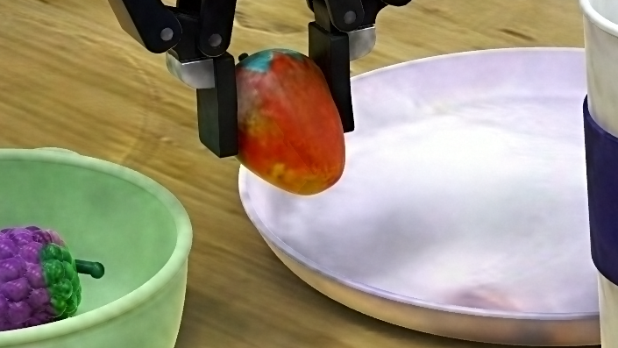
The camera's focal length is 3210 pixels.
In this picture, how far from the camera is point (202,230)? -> 4.2 ft
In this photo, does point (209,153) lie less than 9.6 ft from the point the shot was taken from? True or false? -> True
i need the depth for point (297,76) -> 3.7 ft
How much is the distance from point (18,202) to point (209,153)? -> 0.4 ft
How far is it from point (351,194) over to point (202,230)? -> 0.2 ft
